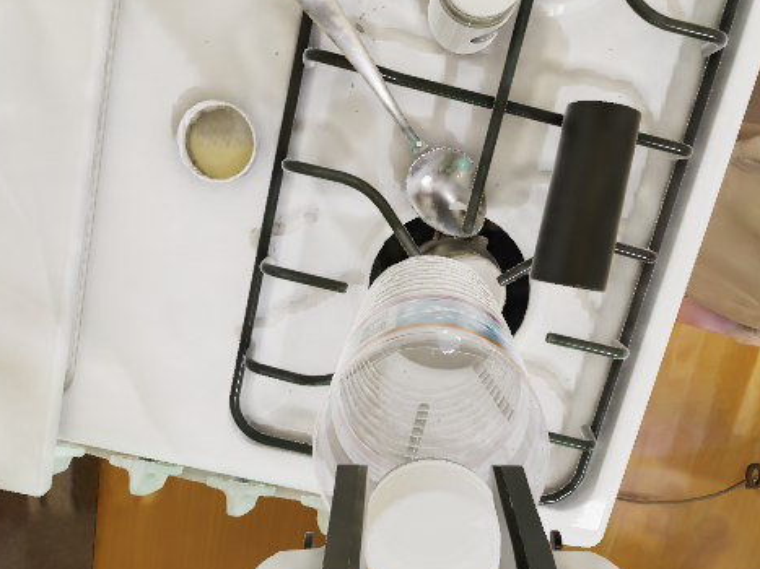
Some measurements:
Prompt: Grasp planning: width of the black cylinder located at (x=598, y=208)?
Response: About 38 millimeters

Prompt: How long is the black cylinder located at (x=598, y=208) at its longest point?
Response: About 90 millimeters

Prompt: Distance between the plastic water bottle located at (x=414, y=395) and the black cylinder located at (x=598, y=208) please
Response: About 217 millimeters

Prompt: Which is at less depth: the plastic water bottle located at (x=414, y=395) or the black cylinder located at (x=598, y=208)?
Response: The plastic water bottle

